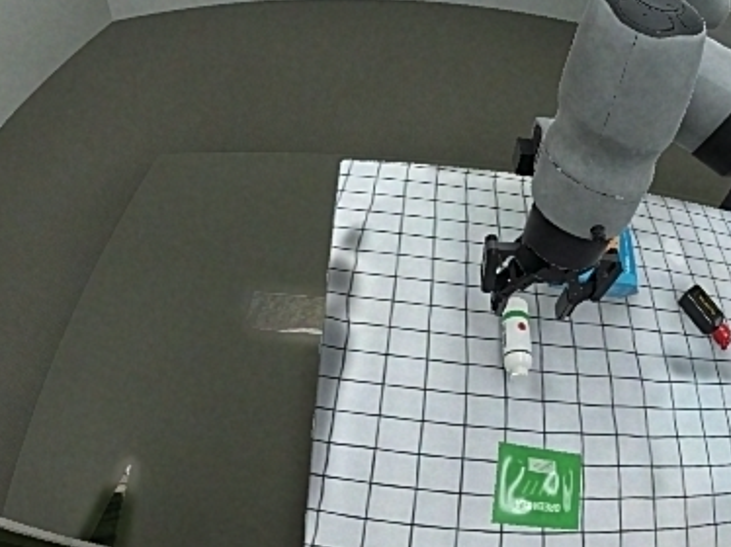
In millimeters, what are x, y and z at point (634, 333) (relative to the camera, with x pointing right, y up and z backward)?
(359, -76, -530)

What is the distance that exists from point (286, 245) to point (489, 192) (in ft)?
3.279

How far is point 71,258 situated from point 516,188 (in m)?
1.658

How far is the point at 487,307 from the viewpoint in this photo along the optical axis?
557mm

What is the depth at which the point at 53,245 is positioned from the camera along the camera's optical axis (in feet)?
5.261

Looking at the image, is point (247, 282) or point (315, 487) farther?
point (247, 282)

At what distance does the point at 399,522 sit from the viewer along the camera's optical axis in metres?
0.400

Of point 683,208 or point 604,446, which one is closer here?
point 604,446

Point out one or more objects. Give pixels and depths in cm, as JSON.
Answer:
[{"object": "green packet", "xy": [552, 491], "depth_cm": 40.8}, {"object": "black bottle", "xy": [688, 301], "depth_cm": 53.0}, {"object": "white bottle", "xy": [518, 323], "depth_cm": 50.3}]

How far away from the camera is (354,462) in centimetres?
44.0

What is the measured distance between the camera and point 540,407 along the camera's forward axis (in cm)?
47.3

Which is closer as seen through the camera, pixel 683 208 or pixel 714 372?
pixel 714 372

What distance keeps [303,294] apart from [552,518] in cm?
113.5

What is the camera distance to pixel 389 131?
1996mm

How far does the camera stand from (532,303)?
0.560m

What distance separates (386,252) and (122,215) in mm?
1512

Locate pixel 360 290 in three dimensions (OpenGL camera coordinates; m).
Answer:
(-0.006, -0.021, -0.574)

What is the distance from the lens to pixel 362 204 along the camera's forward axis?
67.0cm
